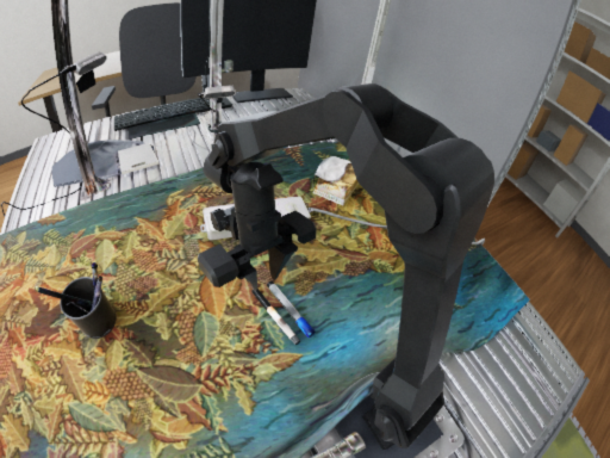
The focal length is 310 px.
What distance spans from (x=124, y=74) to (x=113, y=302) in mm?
1548

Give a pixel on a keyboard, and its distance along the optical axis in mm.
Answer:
(122, 122), 936 mm

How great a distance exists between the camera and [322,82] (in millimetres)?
1241

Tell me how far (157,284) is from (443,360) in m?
0.56

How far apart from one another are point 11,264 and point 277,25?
1.19m

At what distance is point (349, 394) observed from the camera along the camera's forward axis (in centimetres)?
40.2

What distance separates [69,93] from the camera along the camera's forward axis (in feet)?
1.64

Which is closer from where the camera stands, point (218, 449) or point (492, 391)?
point (218, 449)

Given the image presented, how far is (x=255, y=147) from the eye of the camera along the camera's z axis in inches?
12.70

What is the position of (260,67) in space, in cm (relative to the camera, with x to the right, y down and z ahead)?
(-18.3, -66.2, 114.7)

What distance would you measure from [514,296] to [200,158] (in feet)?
3.03

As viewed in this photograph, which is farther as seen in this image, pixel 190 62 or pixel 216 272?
pixel 190 62

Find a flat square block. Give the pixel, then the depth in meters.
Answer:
(141,153), 0.817 meters

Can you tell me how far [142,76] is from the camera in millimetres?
1482

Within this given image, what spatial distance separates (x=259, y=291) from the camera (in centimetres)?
55.8

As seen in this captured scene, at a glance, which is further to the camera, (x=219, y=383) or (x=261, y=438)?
(x=219, y=383)

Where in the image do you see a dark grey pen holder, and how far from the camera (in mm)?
(83, 319), 393 mm

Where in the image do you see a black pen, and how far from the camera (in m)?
(70, 298), 0.410 m

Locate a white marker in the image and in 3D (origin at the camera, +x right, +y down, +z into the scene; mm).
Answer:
(280, 297), at (-44, 124, 552)

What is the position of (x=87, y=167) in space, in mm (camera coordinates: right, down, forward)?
(-544, -153, 634)

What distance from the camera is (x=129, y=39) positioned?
1.32 m

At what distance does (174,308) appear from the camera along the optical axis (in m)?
0.52
